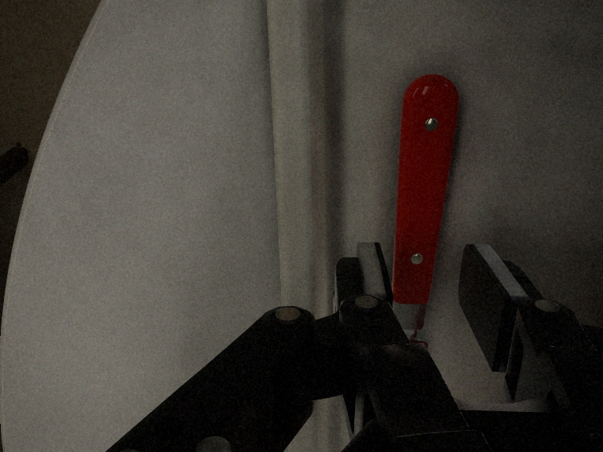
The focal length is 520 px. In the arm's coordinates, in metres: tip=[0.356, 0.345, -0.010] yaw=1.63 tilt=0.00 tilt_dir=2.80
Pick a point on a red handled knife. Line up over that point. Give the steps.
Red handled knife: at (414, 248)
Where the gripper would land: (405, 237)
Gap right in the picture ≈ 0.004 m
Gap up in the picture ≈ -0.004 m
Picture right, in the arm's axes = (cos(yaw), sin(yaw)) = (cos(1.63), sin(1.63)) = (-0.059, 0.998)
Picture up, in the arm's axes = (-sin(yaw), cos(yaw)) = (-0.998, -0.059)
Move = gap right × picture right + gap up × picture up = 0.004 × (-0.059, 0.998) + (-0.004) × (-0.998, -0.059) = (0.004, 0.004) m
New position = tip + move = (0.356, 0.345) + (0.004, 0.004) = (0.360, 0.349) m
Distance to move = √(0.004² + 0.004²) = 0.006 m
Lined up before moving (within 0.02 m)? 0.006 < 0.02, so yes
